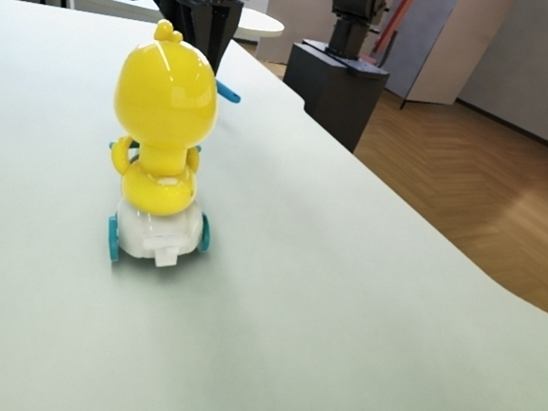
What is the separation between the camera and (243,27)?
110.1 cm

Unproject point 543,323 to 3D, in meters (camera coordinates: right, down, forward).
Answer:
(0.182, 0.080, 0.243)

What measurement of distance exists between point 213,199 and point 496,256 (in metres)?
1.926

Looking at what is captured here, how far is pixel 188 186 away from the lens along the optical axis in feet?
0.561

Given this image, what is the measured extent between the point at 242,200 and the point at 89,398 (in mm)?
161

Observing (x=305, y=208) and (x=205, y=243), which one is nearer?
(x=205, y=243)

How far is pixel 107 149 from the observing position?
25.9 centimetres

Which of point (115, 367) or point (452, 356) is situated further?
point (452, 356)

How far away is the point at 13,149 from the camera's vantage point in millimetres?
225

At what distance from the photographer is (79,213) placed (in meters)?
0.196

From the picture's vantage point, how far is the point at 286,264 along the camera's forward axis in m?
0.216

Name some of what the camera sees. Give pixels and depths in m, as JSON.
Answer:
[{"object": "yellow duck toy", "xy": [145, 97], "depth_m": 0.129}]

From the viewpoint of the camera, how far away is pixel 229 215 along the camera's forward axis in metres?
0.237

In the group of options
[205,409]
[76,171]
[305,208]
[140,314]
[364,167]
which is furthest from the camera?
[364,167]

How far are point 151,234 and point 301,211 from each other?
13.4 centimetres

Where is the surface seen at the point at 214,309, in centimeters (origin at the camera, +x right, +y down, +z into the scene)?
(-3.3, 5.6, 17.3)

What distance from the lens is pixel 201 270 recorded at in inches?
7.50

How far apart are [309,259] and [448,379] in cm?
9.6
